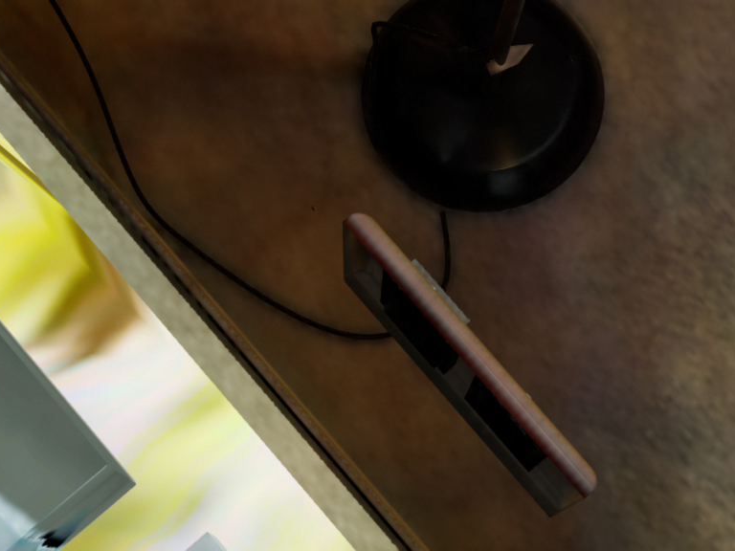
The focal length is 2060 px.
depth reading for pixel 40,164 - 6.4 feet
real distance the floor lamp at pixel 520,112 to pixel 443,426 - 1.0 feet
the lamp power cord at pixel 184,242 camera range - 6.3 feet
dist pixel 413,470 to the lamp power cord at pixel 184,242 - 1.0 feet
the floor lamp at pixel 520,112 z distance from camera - 6.3 feet
